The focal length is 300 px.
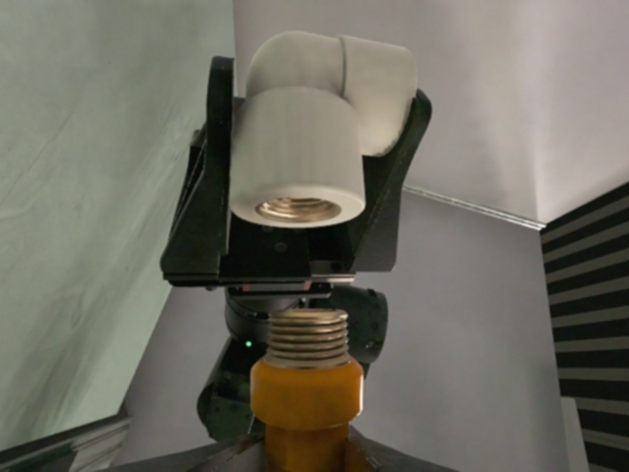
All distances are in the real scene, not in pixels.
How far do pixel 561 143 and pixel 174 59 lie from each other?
0.827 meters

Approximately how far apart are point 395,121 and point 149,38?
15.10 inches

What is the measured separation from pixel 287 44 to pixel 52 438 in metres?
0.524

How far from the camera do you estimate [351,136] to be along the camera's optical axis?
74mm

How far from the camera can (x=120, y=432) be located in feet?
1.793

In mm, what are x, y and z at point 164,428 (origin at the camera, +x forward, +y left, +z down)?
(596, 302, 387)

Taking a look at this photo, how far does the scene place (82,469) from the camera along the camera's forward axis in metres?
0.441

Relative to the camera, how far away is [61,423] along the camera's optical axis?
0.370 meters

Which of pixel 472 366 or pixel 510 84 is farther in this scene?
pixel 472 366

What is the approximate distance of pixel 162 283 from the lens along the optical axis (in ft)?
1.883

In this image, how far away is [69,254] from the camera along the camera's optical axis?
304 millimetres

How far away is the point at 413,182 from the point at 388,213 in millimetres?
879

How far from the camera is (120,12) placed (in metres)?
0.285

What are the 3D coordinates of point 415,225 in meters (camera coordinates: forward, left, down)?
(0.906, -0.309, -0.032)

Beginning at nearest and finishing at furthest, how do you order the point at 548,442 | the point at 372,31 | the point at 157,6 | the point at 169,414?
the point at 157,6, the point at 372,31, the point at 169,414, the point at 548,442

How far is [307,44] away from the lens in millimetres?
76

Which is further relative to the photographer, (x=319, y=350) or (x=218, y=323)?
(x=218, y=323)

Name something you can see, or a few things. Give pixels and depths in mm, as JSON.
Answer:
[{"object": "orange water faucet", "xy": [308, 386], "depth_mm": 60}, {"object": "white pipe fitting", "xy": [327, 96], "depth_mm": 71}]
